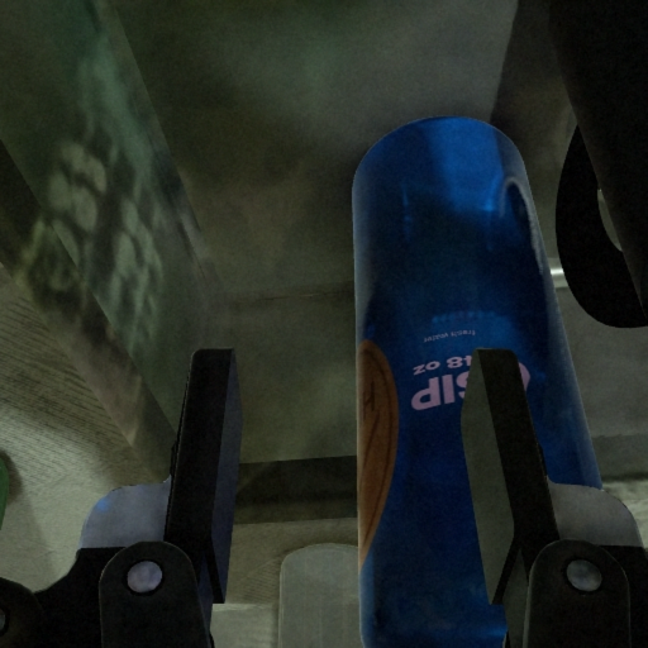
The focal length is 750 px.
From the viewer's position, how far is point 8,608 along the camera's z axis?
3.62 inches

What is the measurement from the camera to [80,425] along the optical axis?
31.3 centimetres

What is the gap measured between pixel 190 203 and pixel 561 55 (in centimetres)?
22.1

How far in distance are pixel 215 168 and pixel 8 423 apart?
0.170m

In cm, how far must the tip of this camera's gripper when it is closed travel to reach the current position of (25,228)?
16.2

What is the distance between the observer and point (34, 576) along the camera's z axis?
17.71 inches

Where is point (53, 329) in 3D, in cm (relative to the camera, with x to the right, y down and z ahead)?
(-9.6, 0.2, 26.6)

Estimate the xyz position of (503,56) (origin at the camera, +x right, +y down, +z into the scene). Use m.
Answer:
(0.083, -0.125, 0.350)

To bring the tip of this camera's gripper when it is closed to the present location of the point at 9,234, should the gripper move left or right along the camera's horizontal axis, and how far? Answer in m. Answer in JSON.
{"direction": "left", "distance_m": 0.107}

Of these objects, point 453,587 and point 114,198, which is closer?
point 453,587

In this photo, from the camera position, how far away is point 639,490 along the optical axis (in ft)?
1.217

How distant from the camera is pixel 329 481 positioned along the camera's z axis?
39.9 cm

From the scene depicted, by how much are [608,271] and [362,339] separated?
102 mm

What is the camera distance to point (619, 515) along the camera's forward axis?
10.7 cm

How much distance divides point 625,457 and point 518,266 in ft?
0.453

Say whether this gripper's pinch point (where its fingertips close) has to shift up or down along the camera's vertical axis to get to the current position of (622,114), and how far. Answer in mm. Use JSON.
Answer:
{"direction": "up", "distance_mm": 70}

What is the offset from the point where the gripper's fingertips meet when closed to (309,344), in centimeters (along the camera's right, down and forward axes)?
(-1.4, 0.3, 32.2)

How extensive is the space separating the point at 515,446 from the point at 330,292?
0.368 m

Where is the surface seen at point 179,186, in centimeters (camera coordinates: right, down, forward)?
(-7.9, -7.5, 41.2)

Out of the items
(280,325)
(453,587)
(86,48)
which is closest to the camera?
(453,587)

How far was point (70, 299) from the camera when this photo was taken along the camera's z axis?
0.922 ft

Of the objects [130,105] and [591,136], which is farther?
[130,105]

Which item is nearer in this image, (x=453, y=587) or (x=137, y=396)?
(x=453, y=587)

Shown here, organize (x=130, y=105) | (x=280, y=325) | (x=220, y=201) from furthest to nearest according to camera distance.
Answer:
(x=280, y=325) → (x=220, y=201) → (x=130, y=105)

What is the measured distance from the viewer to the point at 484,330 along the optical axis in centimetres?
28.3

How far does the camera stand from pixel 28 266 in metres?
0.252

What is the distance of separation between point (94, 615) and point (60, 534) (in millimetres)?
332
